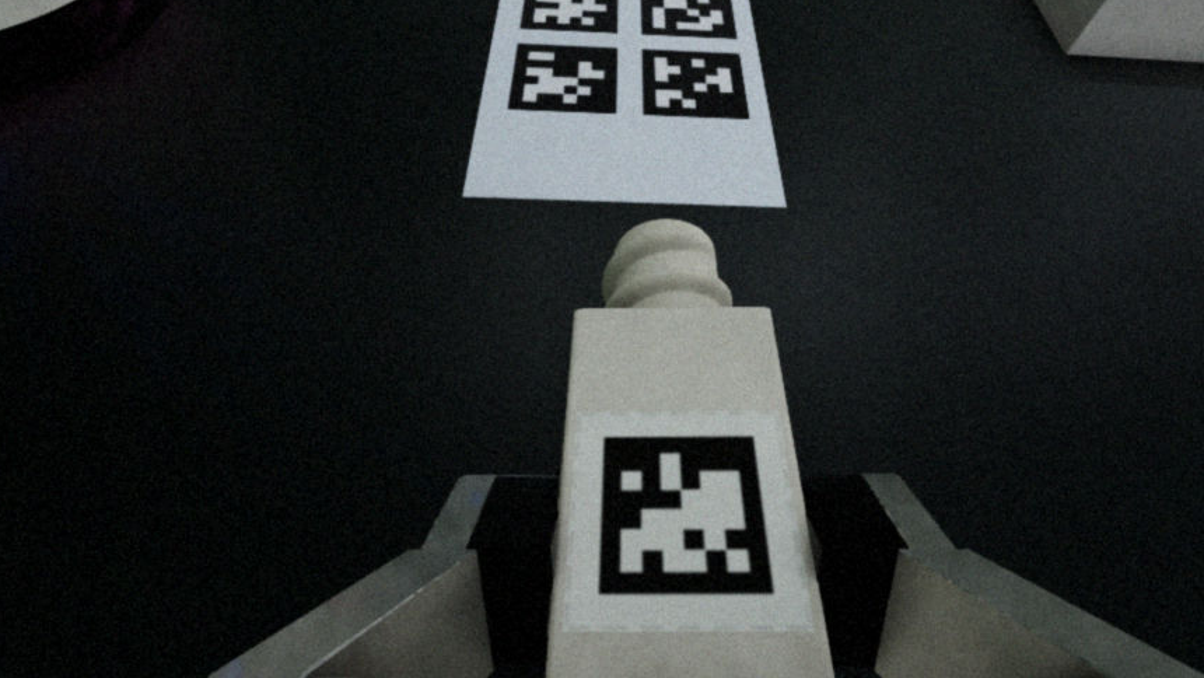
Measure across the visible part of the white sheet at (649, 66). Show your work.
Actual size ≈ 13.0 cm
Opposite edges: (488, 61), (761, 71)
Size in the image = √((761 - 488)² + (71 - 61)²) = 273 px
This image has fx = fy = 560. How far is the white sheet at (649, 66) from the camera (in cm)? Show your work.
Distance = focal length × actual size / size in the image = 560 × 13.0 / 273 = 26.7 cm
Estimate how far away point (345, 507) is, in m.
0.164
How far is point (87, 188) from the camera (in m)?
0.216
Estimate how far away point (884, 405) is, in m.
0.189
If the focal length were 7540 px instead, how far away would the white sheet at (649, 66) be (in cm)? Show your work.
Distance = focal length × actual size / size in the image = 7540 × 13.0 / 273 = 359.0 cm
